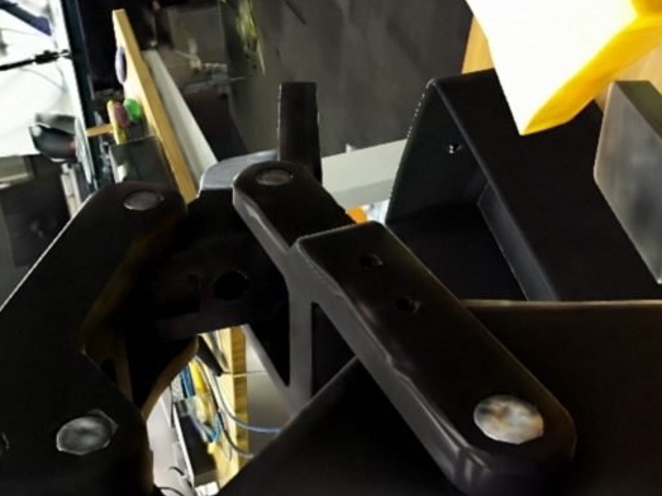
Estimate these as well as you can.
> Calculate the end-effector-frame translation, excluding approach, that aligns the gripper with the spot at pixel (591,203).
[A] 91 mm to the right / 108 mm down
[B] 91 mm to the left / 108 mm up
[C] 91 mm to the left / 108 mm down
[D] 91 mm to the right / 108 mm up
[A]
> Would the spot at pixel (591,203) remain out ahead of the end effector after it moves 90 mm forward?
[A] No
[B] Yes
[B]
